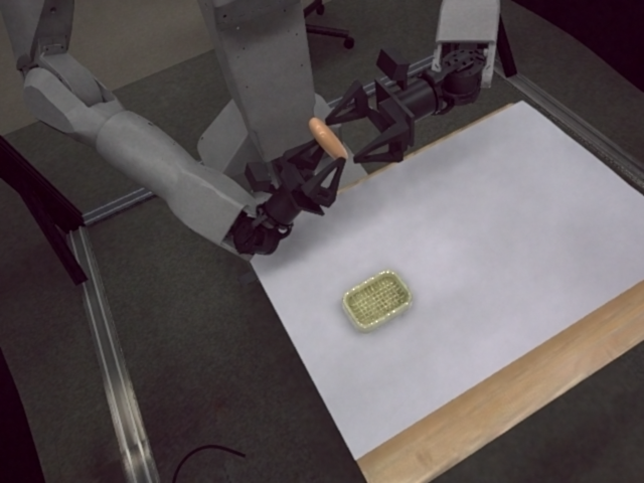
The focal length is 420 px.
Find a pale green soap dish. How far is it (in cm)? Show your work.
Position in the image: (376, 301)
Opposite edges: (349, 318), (405, 284)
Size in the image = sqrt((405 - 349)^2 + (318 - 284)^2) = 66 px
Actual size: about 12.7 cm
Distance from the camera = focal length * actual size / size in the image = 420 * 12.7 / 66 = 80.8 cm
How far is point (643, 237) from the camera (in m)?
0.843
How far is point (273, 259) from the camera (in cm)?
90.6
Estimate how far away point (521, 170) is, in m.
0.959
